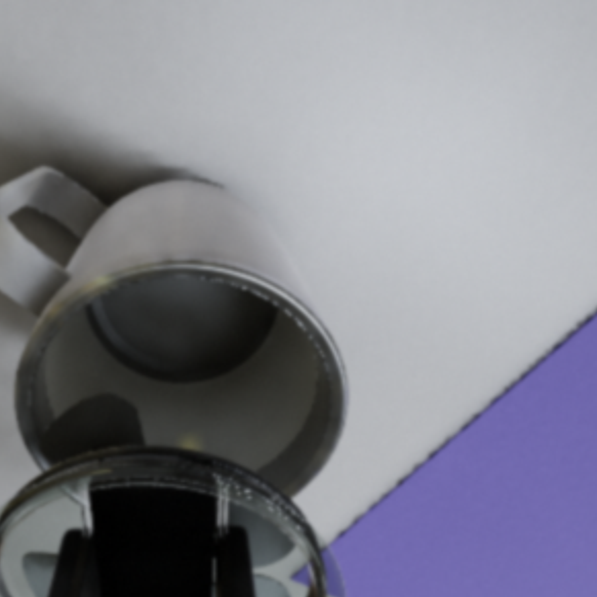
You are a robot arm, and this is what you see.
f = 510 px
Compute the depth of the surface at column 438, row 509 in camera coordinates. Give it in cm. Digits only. 29.5
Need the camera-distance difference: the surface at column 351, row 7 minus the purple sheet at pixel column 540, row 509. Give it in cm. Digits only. -11.6
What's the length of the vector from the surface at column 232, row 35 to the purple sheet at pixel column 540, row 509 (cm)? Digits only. 28.6
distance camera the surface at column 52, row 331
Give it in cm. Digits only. 11.3
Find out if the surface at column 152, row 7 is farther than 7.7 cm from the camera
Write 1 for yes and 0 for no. 1
